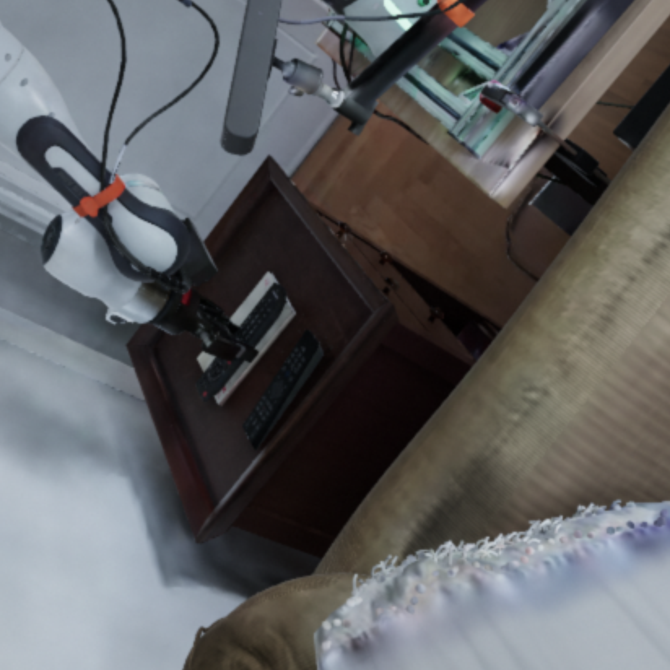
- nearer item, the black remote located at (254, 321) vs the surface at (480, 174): the surface at (480, 174)
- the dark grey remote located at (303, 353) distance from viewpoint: 1.4 metres
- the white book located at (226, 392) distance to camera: 1.5 metres
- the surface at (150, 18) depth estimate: 2.5 metres
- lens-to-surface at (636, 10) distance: 1.1 metres
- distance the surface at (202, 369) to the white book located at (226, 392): 0.1 metres
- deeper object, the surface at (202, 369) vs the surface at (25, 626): the surface at (202, 369)
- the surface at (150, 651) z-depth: 1.3 metres
